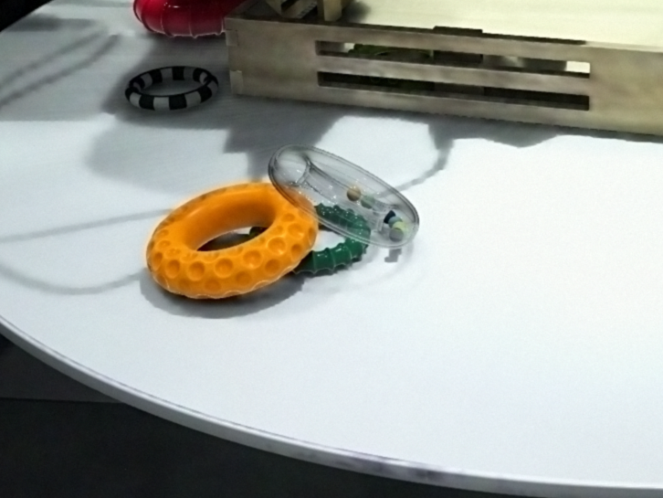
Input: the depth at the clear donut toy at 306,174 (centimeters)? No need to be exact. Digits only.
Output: 73
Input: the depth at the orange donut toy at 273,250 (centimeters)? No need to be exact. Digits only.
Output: 72
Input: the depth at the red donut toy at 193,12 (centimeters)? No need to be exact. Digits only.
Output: 106
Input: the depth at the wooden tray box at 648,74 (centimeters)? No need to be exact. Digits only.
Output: 85
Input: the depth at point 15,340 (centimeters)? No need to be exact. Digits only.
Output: 73
